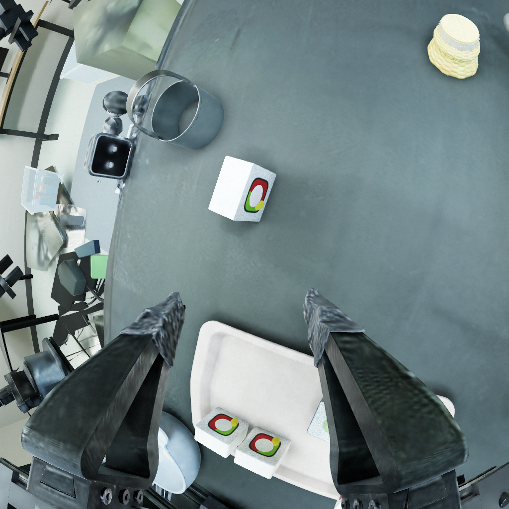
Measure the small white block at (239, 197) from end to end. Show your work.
Actual size ≈ 3.7 cm
Edge pixels: (232, 220), (251, 163)
Size in the image = √((251 − 232)² + (220 − 163)²) = 60 px
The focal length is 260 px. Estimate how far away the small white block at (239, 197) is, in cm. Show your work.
Depth = focal length × actual size ÷ size in the image = 260 × 3.7 ÷ 60 = 16.0 cm
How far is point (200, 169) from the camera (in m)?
0.217
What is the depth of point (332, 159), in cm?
16.5
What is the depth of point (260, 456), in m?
0.172
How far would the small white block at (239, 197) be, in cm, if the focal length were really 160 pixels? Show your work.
Depth = focal length × actual size ÷ size in the image = 160 × 3.7 ÷ 60 = 9.9 cm
